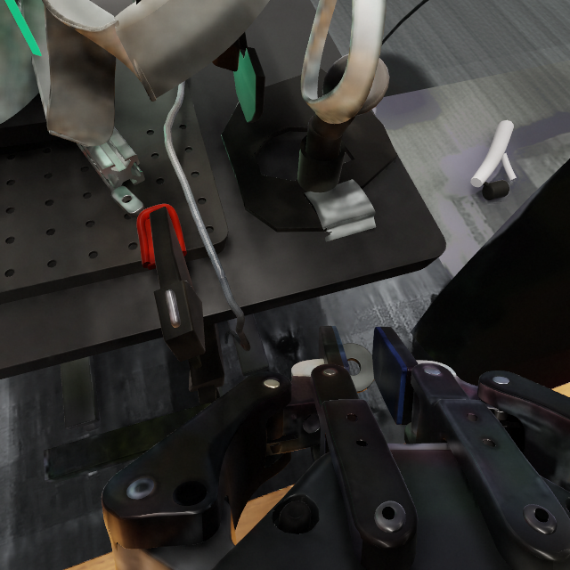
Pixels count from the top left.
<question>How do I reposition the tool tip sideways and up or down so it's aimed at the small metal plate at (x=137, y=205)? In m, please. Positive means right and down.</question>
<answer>-0.127, -0.049</answer>
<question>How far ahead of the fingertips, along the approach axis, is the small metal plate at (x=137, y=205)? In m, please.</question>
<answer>0.125</answer>
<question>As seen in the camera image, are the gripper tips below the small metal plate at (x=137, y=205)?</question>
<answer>yes</answer>
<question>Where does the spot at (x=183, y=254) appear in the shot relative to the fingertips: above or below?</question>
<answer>above</answer>
